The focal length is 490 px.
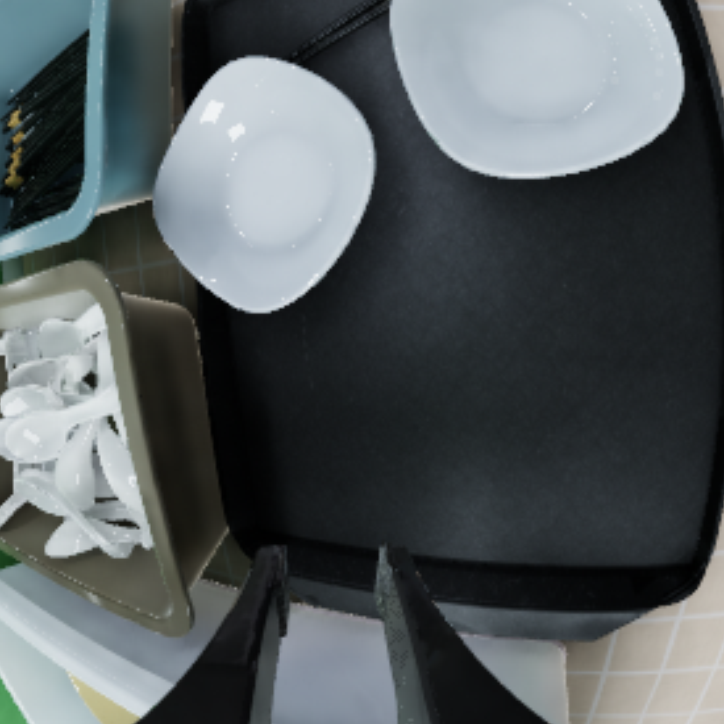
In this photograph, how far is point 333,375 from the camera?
0.873 ft

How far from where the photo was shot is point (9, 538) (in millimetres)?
330

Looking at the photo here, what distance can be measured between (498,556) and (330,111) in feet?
0.820

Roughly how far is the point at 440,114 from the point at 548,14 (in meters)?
0.081

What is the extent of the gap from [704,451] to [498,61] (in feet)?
0.703

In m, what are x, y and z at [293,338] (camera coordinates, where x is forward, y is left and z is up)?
(0.271, 0.038, 0.013)

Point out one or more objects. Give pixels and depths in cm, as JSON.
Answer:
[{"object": "white spoon", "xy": [43, 438], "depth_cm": 30.4}, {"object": "white bowl", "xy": [283, 209], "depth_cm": 25.3}]

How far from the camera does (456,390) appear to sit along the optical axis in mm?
242

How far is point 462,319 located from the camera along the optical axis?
23.3 centimetres

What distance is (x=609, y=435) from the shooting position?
0.216m

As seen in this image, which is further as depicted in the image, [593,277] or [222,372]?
[222,372]

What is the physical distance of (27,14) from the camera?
243 millimetres

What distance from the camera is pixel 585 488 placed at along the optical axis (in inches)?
8.87

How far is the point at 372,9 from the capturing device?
207mm

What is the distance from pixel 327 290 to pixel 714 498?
233 millimetres

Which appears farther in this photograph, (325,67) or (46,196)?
(46,196)

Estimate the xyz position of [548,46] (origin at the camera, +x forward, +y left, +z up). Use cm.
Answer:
(18.4, -9.2, 14.6)

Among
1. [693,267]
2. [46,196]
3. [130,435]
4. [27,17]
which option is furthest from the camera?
[46,196]
